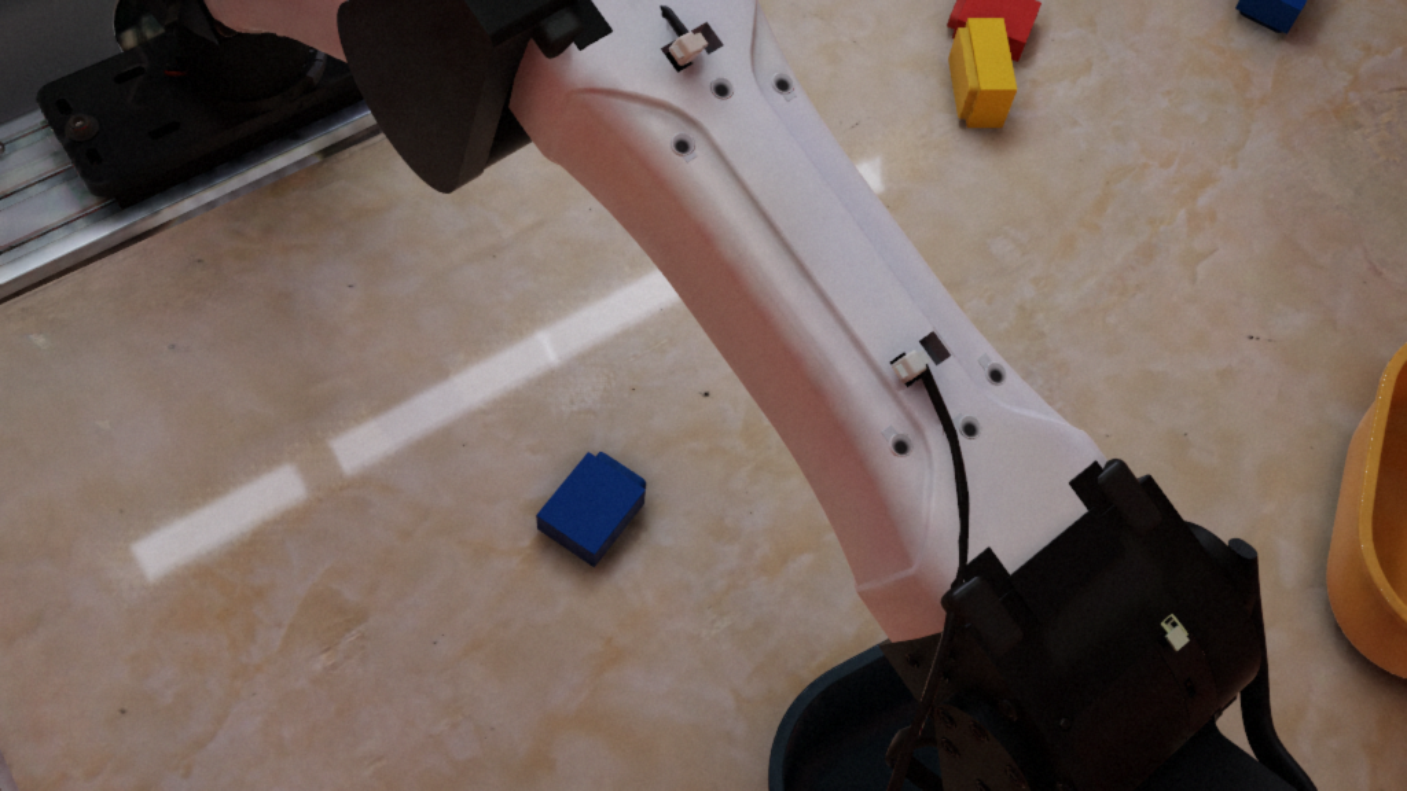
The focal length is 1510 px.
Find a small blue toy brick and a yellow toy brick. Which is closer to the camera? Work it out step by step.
Small blue toy brick: at (570, 512), depth ≈ 66.4 cm
Yellow toy brick: at (995, 85), depth ≈ 77.3 cm
Depths: 66.4 < 77.3
Closer to the camera: small blue toy brick
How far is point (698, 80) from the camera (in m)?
0.38
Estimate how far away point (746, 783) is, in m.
0.63
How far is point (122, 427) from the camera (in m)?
0.69
